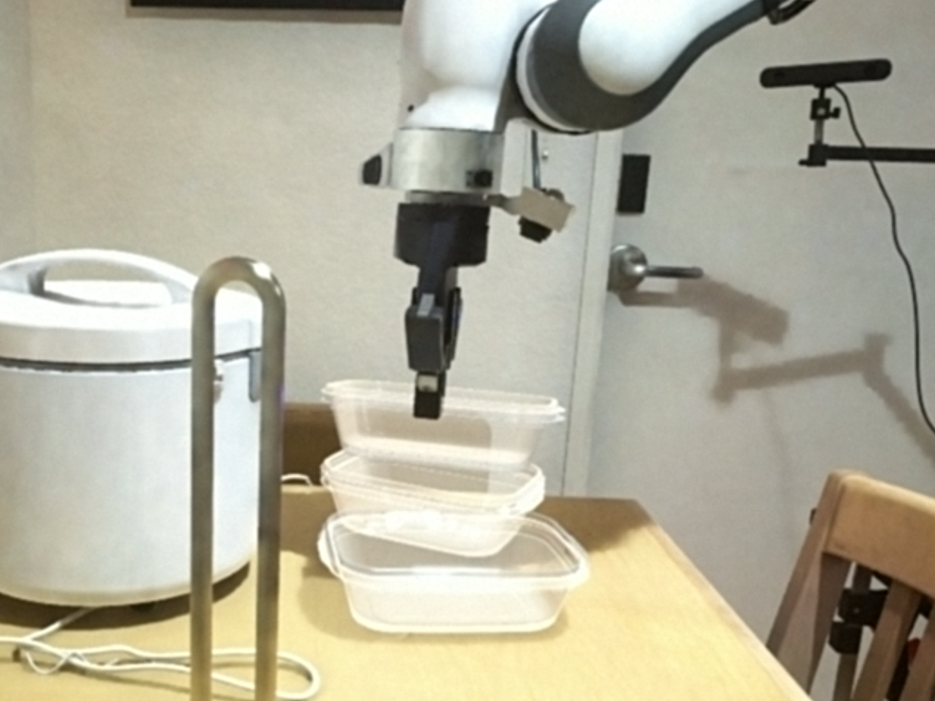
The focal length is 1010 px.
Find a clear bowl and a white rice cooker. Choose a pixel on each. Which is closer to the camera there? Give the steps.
Clear bowl: pixel (376, 432), depth: about 86.0 cm
White rice cooker: pixel (50, 445), depth: about 72.4 cm
Compare the depths: 72.4 < 86.0
Closer to the camera: white rice cooker
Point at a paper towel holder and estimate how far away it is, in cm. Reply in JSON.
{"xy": [200, 600], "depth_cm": 42.6}
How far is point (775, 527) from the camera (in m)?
2.086
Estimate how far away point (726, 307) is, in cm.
198.4
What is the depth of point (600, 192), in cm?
178.7
